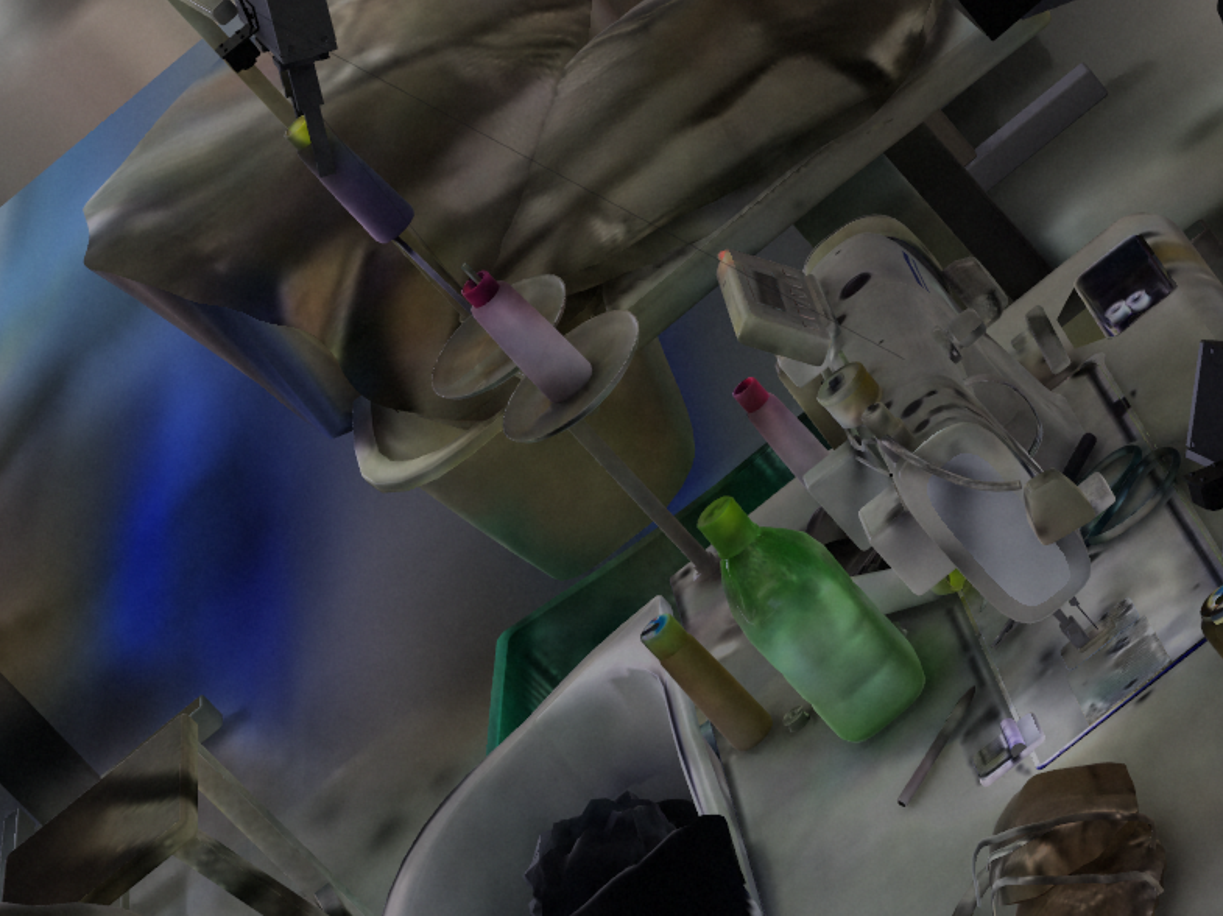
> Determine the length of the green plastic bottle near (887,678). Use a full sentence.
Physically, the green plastic bottle near (887,678) is about 0.6 feet in length.
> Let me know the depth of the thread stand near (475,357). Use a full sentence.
The estimated depth of the thread stand near (475,357) from the camera is 10.0 feet.
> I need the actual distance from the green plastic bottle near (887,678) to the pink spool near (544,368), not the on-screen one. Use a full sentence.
The green plastic bottle near (887,678) and the pink spool near (544,368) sit about 1.1 feet from each other.
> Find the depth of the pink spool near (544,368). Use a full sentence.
The distance between the camera and the pink spool near (544,368) comes out to 9.5 feet.
